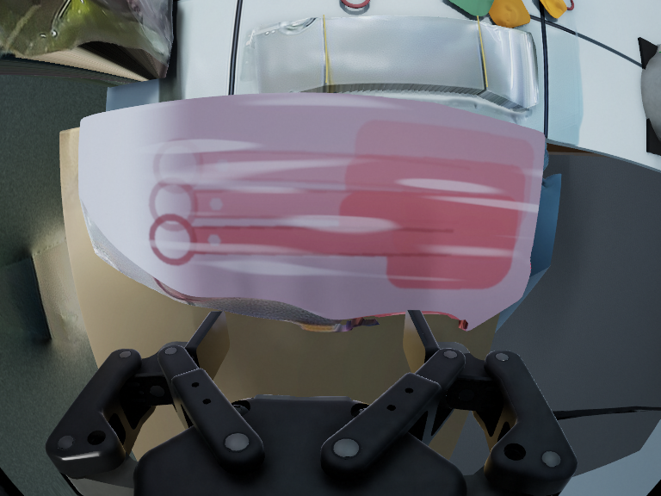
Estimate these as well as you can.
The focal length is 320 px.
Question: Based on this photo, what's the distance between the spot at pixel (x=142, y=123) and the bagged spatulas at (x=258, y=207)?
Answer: Roughly 88 millimetres in a straight line.

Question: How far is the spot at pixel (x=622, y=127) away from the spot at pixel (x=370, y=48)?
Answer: Roughly 343 millimetres in a straight line.

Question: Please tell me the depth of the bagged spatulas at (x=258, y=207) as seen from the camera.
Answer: Looks like 168 millimetres.

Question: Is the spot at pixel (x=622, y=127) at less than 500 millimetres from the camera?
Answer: yes

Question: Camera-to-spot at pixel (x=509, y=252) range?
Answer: It's roughly 169 millimetres from the lens.

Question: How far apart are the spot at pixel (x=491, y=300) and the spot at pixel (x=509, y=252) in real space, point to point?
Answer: Best guess: 31 millimetres.

